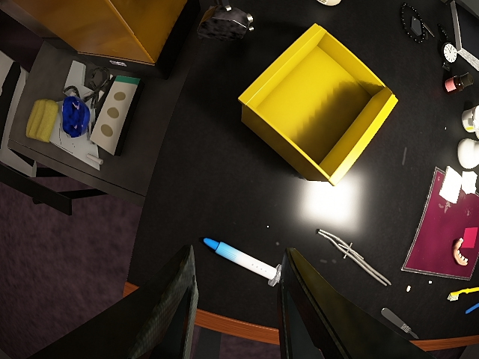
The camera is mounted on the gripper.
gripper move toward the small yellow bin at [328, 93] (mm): 113 right, 38 up, 233 forward
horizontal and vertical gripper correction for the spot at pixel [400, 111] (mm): 230 right, 25 up
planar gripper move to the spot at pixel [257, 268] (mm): 22 right, 145 down
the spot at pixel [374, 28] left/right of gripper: right
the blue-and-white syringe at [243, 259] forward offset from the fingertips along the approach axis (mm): 129
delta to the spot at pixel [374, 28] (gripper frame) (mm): 209 right, 147 up, 293 forward
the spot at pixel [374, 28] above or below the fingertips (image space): above
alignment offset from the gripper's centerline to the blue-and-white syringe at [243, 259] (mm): 6 right, 137 down
